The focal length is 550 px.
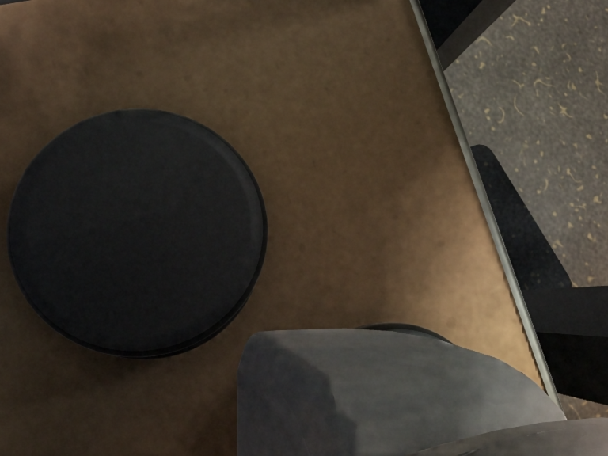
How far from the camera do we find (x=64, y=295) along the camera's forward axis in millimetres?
163

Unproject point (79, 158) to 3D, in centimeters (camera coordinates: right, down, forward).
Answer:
(-6.8, -2.1, 16.9)

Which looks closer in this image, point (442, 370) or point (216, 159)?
point (442, 370)

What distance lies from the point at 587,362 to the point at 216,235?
0.867m

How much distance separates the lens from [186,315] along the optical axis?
168 mm

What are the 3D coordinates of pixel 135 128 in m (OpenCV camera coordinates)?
(-0.052, -0.031, 0.173)

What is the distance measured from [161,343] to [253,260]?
0.037 meters

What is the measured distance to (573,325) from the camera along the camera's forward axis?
0.881 meters

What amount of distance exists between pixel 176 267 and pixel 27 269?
0.042 metres

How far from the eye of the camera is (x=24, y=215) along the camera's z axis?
0.164 meters

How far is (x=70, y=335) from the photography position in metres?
0.164

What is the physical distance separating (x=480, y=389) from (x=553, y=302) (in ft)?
3.369

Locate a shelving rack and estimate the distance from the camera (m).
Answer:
[506, 258], 0.233 m

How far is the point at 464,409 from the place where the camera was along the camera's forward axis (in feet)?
0.309

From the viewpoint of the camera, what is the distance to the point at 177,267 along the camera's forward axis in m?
0.169

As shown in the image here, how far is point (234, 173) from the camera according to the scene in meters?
0.177

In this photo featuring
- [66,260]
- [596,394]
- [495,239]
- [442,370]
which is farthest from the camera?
[596,394]

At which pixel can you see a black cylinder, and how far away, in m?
(144, 241), 0.169 m

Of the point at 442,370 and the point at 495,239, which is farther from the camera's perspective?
the point at 495,239
